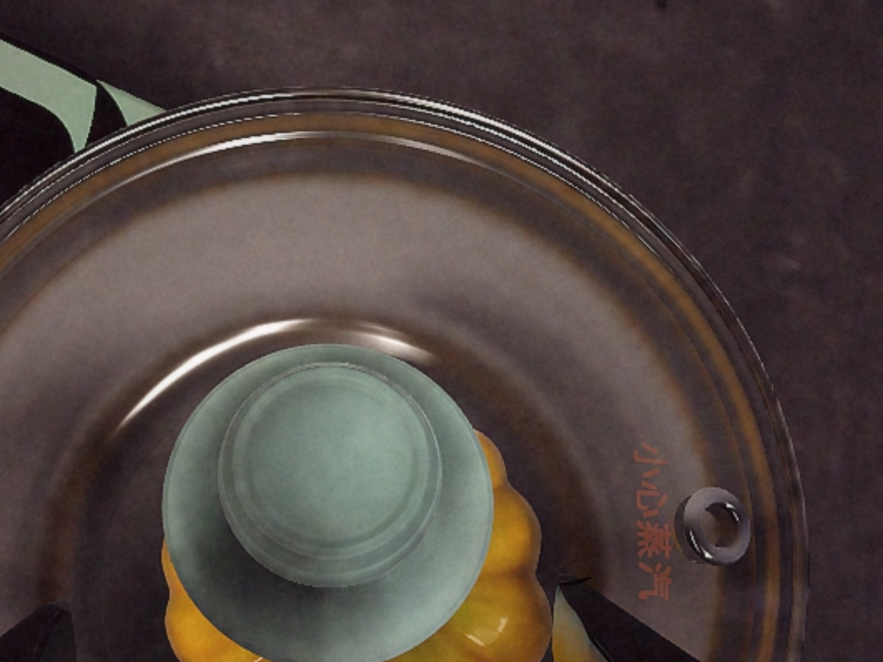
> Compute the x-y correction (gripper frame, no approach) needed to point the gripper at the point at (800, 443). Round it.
Right: 15 cm, down: 8 cm
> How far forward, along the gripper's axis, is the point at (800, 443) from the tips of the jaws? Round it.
20 cm
